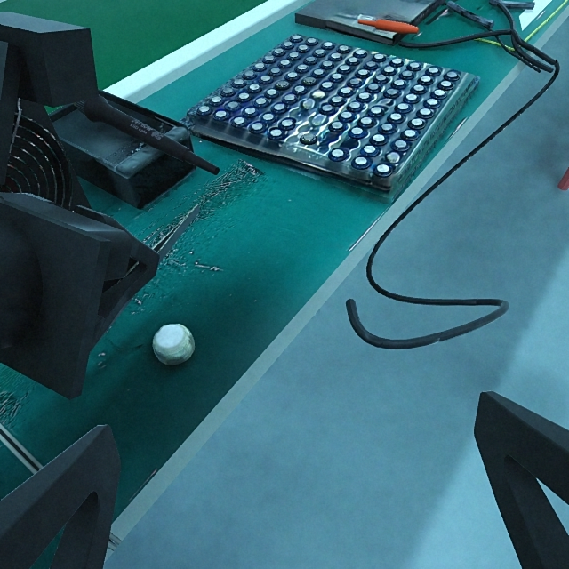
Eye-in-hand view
- How far away does the white short cylinder near x=168, y=348 sit from the point where this was shot? [inches] No need to be exact.
- About 11 in.
- how far away is the white short cylinder near x=168, y=348 from the clear plastic tray near x=315, y=166
[inches] No need to be exact.
- About 8 in.
- Say the depth of the clear plastic tray near x=315, y=166. [inches] No need to be exact.
- About 16 in.
- Pixel x=73, y=246 and pixel x=156, y=422: which is further from the camera?
- Pixel x=156, y=422.
- I'm checking: the black cord near x=353, y=308 further than 4 in from the camera? Return a boolean.
- True
- Give me the depth of pixel x=479, y=340. [inches] No need to be exact.
- About 45 in.
- Range to pixel x=383, y=260? [inches] No need to be exact.
- About 53 in.
